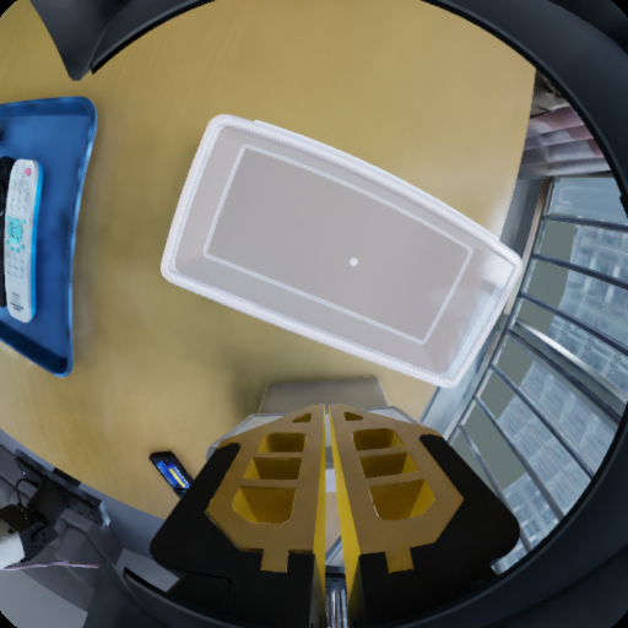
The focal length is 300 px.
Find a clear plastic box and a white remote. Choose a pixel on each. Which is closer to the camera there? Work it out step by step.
Clear plastic box: pixel (287, 191), depth ≈ 13.3 cm
White remote: pixel (25, 210), depth ≈ 15.8 cm
Compare the depths: 13.3 < 15.8
Closer to the camera: clear plastic box
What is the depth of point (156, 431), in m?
0.26
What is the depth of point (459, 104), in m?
0.16
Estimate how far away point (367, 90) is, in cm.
16.0
